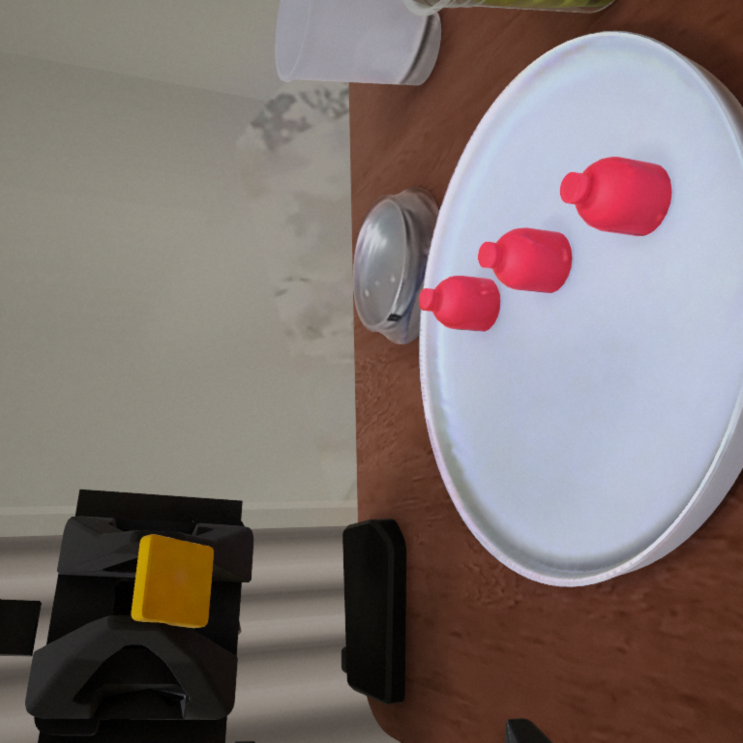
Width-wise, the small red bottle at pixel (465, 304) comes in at 0.03 m.
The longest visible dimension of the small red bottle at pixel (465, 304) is 0.04 m.
